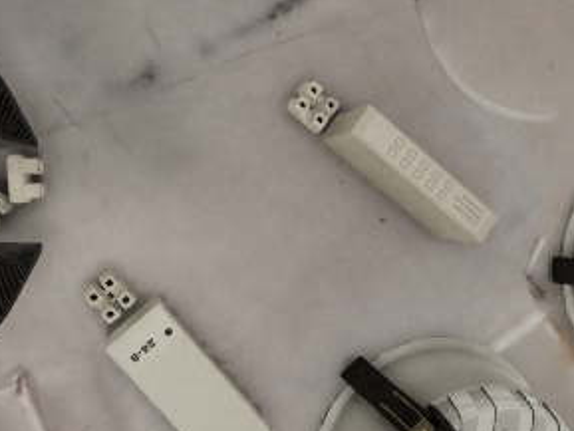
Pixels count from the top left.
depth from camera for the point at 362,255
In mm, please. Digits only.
282
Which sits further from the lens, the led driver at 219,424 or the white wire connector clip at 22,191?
led driver
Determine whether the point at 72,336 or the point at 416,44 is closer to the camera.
point at 72,336
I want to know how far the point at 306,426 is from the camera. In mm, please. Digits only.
274
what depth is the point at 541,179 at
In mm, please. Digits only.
325
